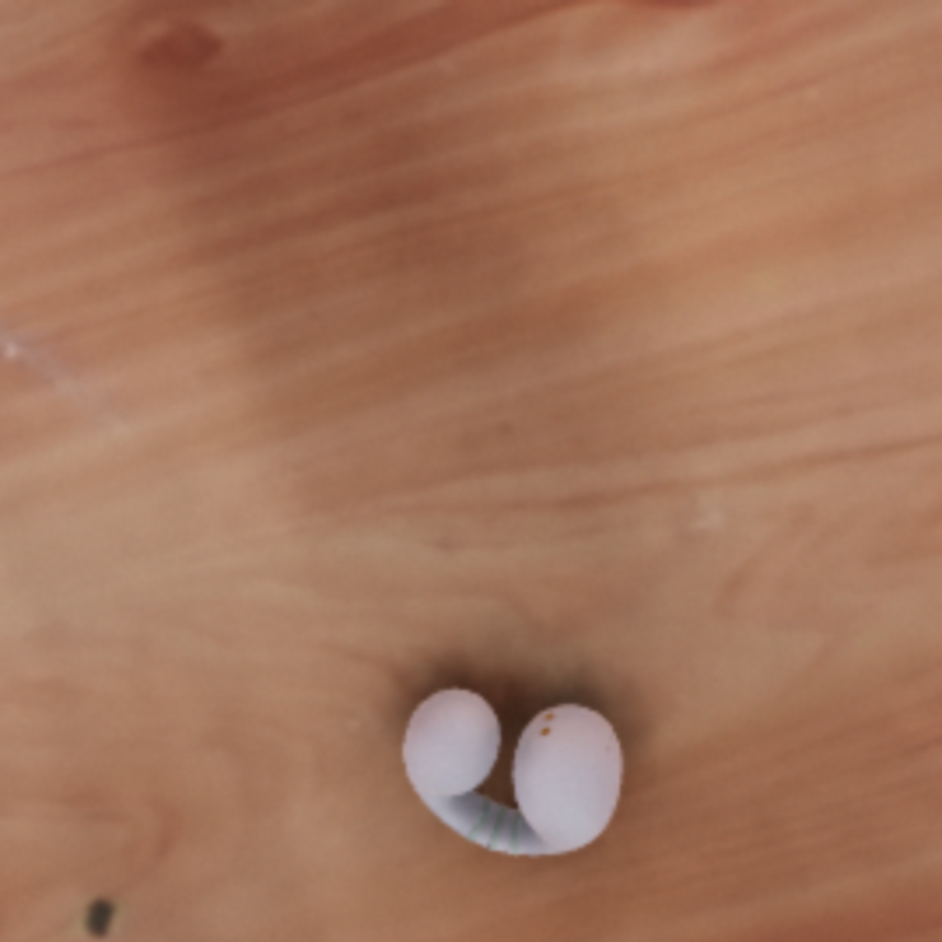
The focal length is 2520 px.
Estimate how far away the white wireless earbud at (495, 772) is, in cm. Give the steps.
True size ≈ 2.6 cm
Endpoints: (406, 761), (619, 789)
Apparent size = √((619 - 406)² + (789 - 761)²) = 215 px
Distance = focal length × true size / apparent size = 2520 × 2.6 / 215 = 30.5 cm
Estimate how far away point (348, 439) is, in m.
0.309
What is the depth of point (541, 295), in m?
0.299
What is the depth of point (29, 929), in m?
0.343
